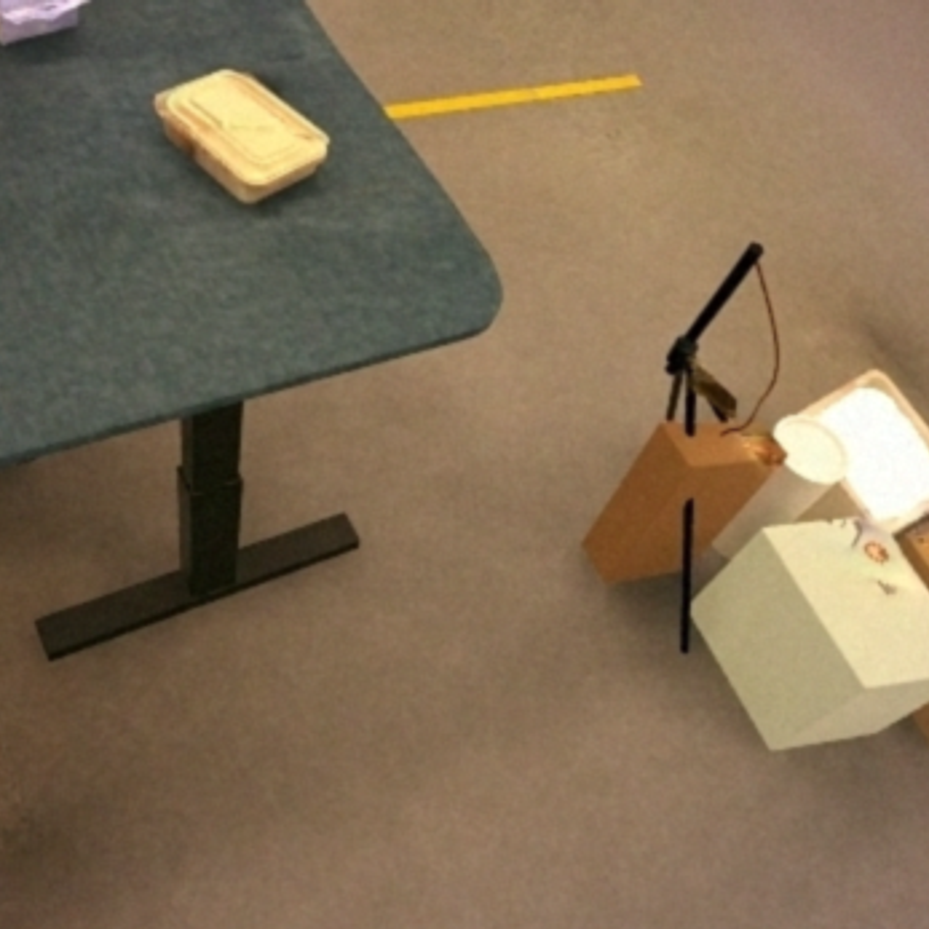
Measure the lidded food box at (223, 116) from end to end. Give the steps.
True size ≈ 19.2 cm
Edge pixels: (184, 83), (297, 179)
Apparent size = √((297 - 184)² + (179 - 83)²) = 148 px
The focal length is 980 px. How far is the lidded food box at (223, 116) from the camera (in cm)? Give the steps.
Depth = focal length · true size / apparent size = 980 · 19.2 / 148 = 127.1 cm
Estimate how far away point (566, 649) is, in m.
1.832
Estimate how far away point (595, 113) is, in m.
2.799
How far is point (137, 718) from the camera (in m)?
1.574
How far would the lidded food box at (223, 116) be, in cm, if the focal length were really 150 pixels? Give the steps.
Depth = focal length · true size / apparent size = 150 · 19.2 / 148 = 19.5 cm
